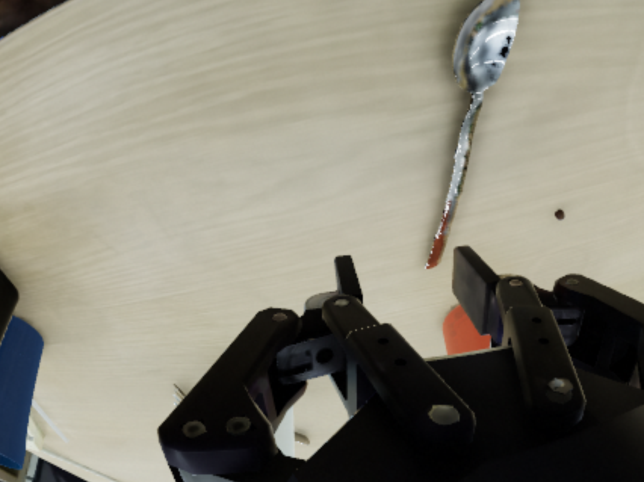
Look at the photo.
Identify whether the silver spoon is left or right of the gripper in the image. right
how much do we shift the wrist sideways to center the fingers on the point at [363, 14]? 16 mm left
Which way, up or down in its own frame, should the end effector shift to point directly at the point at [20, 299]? down
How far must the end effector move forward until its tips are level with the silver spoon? roughly 23 mm
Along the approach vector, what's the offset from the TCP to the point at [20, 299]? roughly 93 mm
